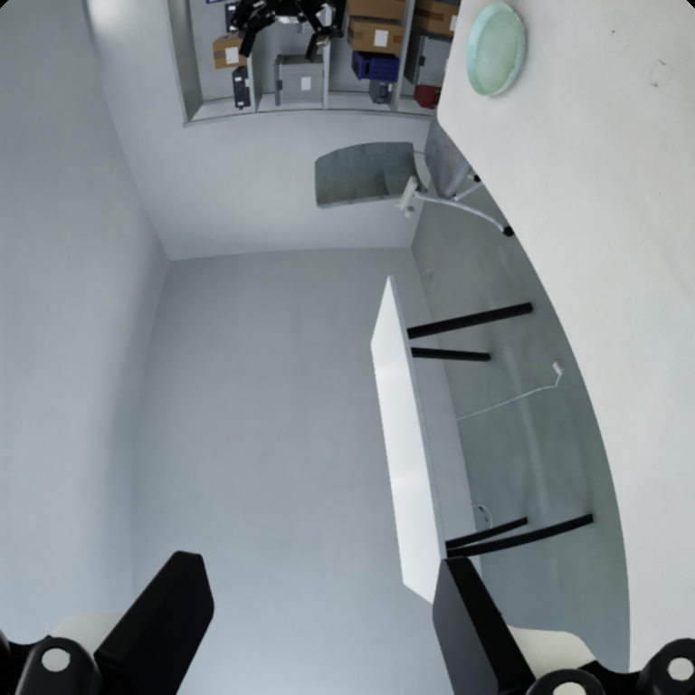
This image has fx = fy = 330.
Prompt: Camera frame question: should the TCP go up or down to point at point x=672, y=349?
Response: Up.

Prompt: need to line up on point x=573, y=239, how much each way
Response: 28.8 cm to the right, then 18.4 cm up.

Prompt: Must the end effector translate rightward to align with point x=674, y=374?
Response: Yes.

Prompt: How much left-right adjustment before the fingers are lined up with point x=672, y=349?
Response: 31.0 cm to the right.

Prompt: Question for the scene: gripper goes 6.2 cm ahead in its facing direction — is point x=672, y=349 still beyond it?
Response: Yes.

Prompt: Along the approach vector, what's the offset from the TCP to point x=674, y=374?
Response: About 13.8 cm.

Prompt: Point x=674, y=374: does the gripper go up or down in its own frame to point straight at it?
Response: Up.

